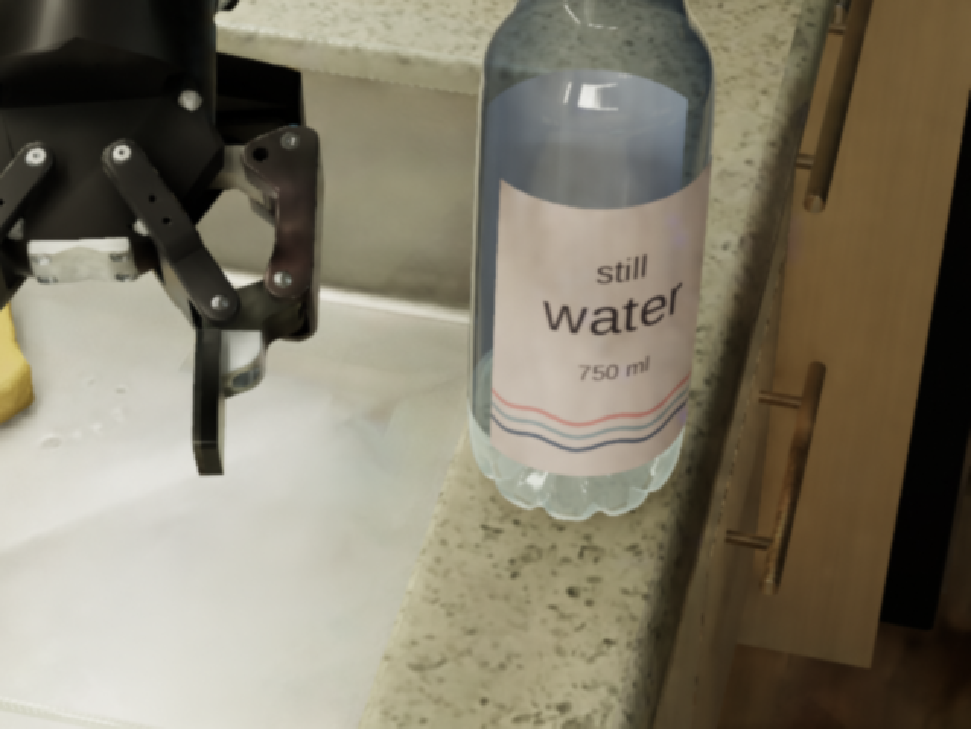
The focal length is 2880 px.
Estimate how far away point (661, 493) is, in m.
1.074
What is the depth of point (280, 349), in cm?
137.8
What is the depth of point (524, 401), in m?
1.026
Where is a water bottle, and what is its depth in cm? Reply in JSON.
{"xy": [606, 50], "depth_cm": 93.6}
